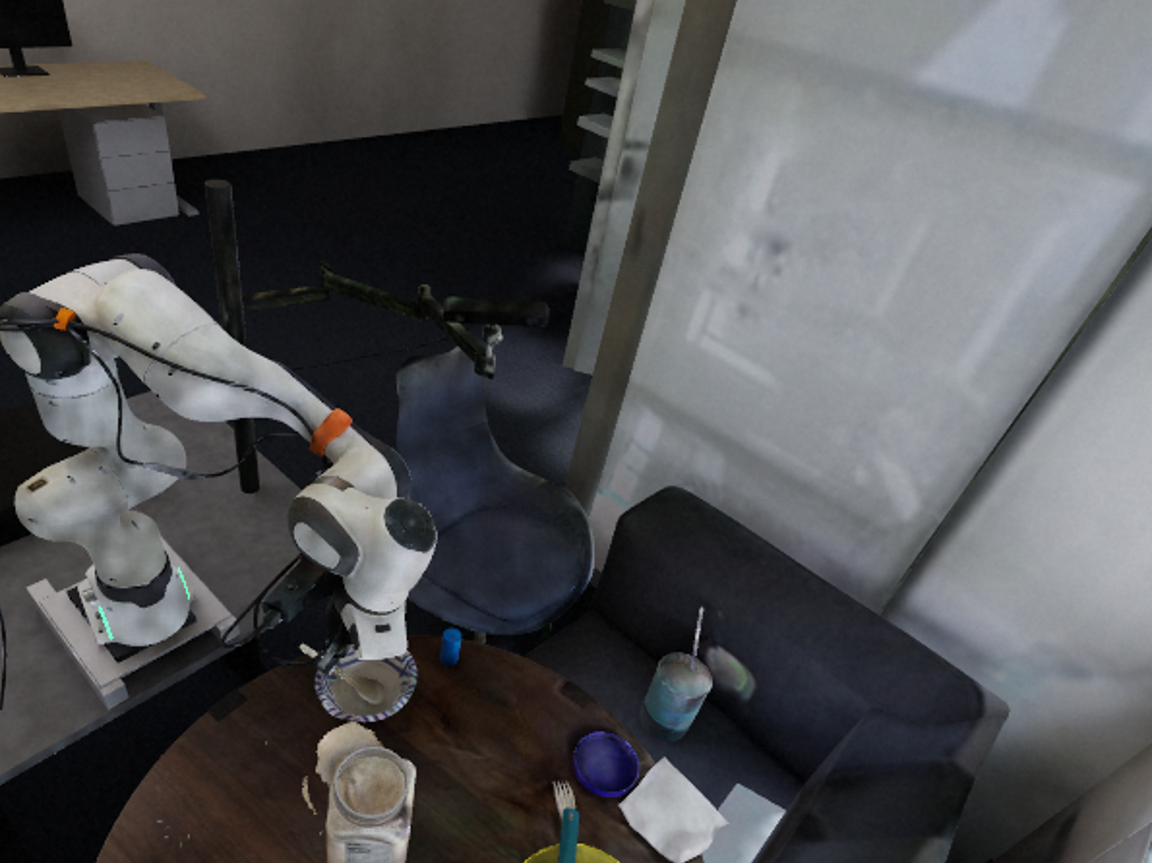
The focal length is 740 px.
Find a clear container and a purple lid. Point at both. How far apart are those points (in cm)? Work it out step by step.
Clear container: pixel (372, 798), depth ≈ 85.9 cm
Purple lid: pixel (599, 774), depth ≈ 105.4 cm
Difference in the image plane ≈ 29.4 cm
Depth difference = 105.4 - 85.9 = 19.5 cm
Straight-line distance = √(difference in the image plane² + depth difference²) = √(29.4² + 19.5²) = 35.3 cm
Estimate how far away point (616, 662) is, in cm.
209.6
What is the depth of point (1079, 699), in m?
1.715
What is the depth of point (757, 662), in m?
1.859
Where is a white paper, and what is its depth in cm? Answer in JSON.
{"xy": [653, 805], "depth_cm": 102.5}
